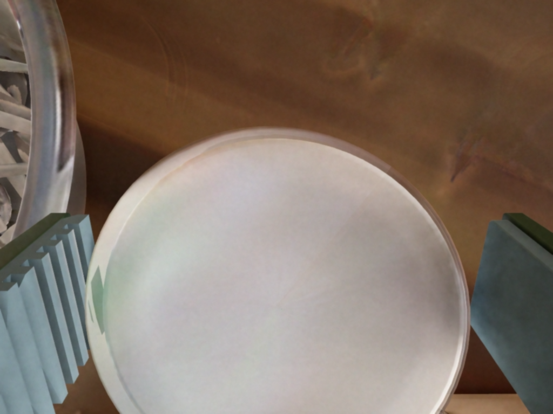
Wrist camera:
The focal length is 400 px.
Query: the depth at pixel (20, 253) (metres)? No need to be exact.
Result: It's 0.06 m away.
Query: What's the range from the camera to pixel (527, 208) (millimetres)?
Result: 259 mm.
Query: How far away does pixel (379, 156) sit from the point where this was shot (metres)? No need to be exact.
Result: It's 0.26 m away.
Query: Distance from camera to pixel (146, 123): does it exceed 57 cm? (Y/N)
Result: N
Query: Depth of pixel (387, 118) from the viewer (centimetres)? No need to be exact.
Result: I'd estimate 27 cm.
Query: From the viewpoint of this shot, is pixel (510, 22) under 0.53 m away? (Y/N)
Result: Y
